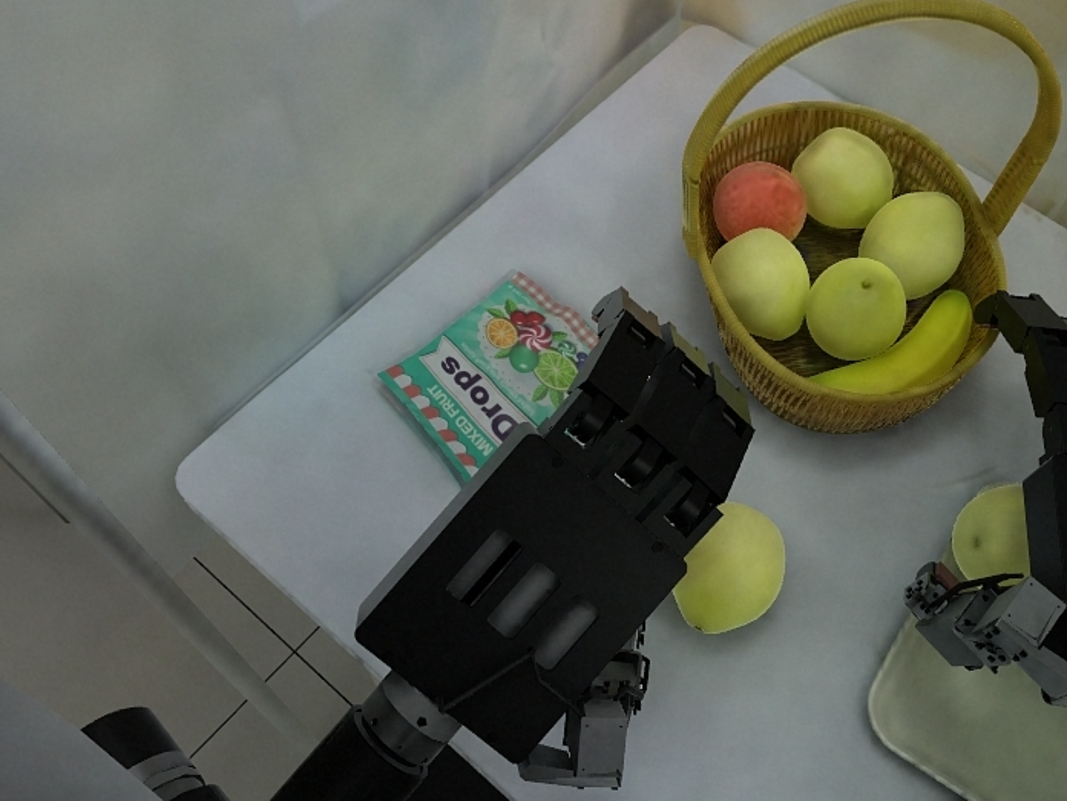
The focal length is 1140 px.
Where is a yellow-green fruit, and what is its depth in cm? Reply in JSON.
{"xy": [854, 330], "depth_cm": 80.6}
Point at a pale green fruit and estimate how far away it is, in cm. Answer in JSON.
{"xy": [919, 253], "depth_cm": 83.3}
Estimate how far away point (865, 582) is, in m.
0.780
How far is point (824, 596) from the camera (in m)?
0.774
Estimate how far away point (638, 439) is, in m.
0.554
